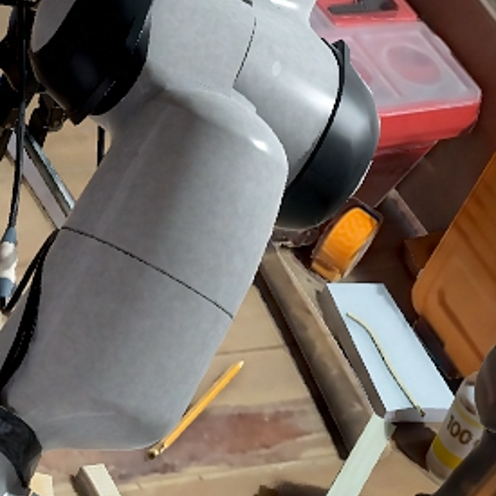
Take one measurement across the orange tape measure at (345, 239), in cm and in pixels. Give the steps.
Real size ≈ 7.0 cm
Edge pixels: (321, 276), (368, 205)
Size in pixels = √((368 − 321)² + (276 − 205)²) = 85 px
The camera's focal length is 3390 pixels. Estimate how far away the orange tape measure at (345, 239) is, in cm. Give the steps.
Distance from the camera = focal length × real size / size in pixels = 3390 × 7.0 / 85 = 279.2 cm
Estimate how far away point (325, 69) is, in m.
2.004
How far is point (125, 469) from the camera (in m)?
2.519
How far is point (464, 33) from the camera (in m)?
2.822
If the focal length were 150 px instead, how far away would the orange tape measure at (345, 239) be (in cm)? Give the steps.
Distance from the camera = focal length × real size / size in pixels = 150 × 7.0 / 85 = 12.4 cm
